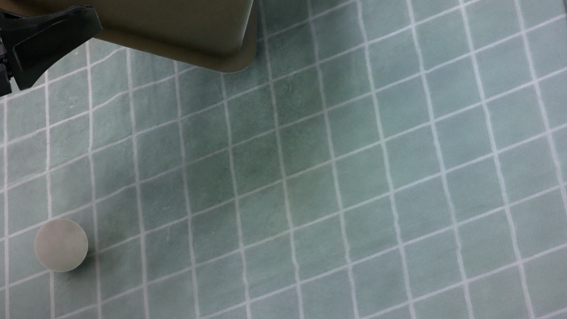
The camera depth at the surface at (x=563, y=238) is 1.28 m.
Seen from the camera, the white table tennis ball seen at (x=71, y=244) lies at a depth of 1.43 m.
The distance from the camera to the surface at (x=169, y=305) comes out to 1.40 m.
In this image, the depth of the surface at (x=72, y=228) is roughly 1.44 m.
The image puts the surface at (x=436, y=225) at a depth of 1.33 m.
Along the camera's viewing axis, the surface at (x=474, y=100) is 1.38 m out.
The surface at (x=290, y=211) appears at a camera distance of 1.40 m.
